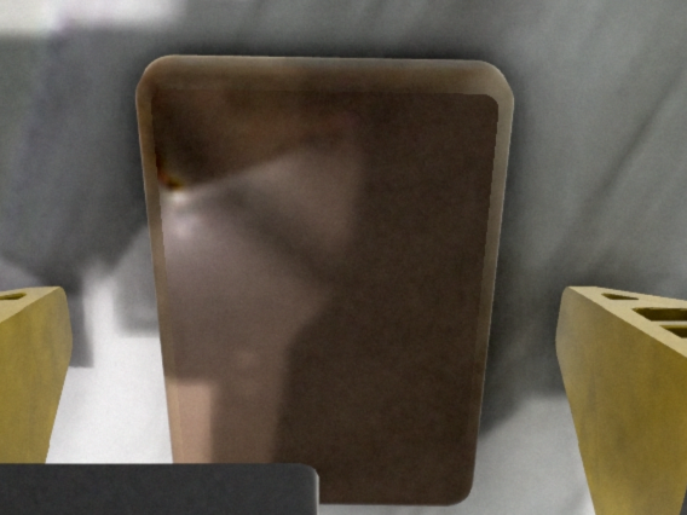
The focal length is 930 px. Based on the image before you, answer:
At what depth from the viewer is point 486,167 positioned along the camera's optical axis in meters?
0.157

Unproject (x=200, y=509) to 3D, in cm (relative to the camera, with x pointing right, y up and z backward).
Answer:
(-1.4, -2.4, -8.8)

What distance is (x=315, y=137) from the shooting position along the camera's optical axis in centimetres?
15.3

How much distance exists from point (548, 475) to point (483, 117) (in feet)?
0.306

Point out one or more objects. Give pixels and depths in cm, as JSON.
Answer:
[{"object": "brown wallet", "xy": [328, 181], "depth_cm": 15.8}]

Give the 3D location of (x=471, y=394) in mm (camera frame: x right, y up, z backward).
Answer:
(25, -27, -181)

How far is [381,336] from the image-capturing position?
0.173m

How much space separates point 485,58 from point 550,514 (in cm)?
11.0

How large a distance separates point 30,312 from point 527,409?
0.342ft

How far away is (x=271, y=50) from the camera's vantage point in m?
0.159

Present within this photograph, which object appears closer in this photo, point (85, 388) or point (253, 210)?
point (253, 210)

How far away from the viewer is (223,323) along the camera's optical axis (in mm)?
171

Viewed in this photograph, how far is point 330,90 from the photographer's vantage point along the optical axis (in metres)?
0.150

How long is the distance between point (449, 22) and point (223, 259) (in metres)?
0.057

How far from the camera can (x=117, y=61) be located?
0.521 feet

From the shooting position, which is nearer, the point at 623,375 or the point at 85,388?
the point at 623,375

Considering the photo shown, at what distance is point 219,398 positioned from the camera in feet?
0.590
